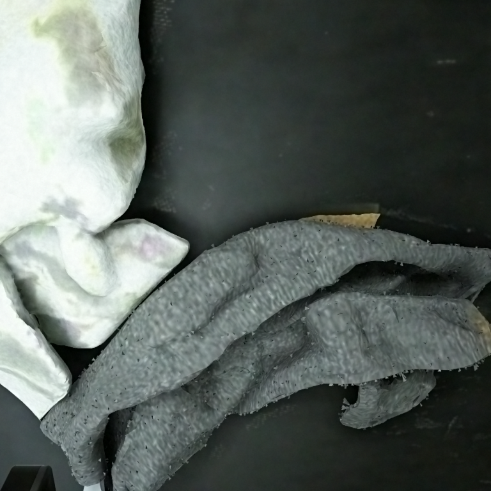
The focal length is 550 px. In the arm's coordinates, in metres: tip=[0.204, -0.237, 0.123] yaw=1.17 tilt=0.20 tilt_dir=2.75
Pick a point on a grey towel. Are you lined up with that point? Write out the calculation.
Grey towel: pixel (294, 325)
Spot straight below the gripper: (261, 290)
Offset right in the picture ~ 0.016 m
Offset up in the picture ~ -0.023 m
Picture right, in the arm's axes = (cos(yaw), sin(yaw)) = (cos(1.17), sin(1.17)) = (0.390, 0.921)
Picture up, in the arm's axes = (-sin(yaw), cos(yaw)) = (-0.921, 0.390)
Move = offset right * picture right + offset up * picture up = 0.016 * (0.390, 0.921) + (-0.023) * (-0.921, 0.390) = (0.027, 0.006) m
Goal = tip + move = (0.204, -0.237) + (0.027, 0.006) = (0.231, -0.231) m
Distance to move = sqrt(0.027**2 + 0.006**2) = 0.028 m
Lined up (within 0.02 m)? 0.028 >= 0.02, so no
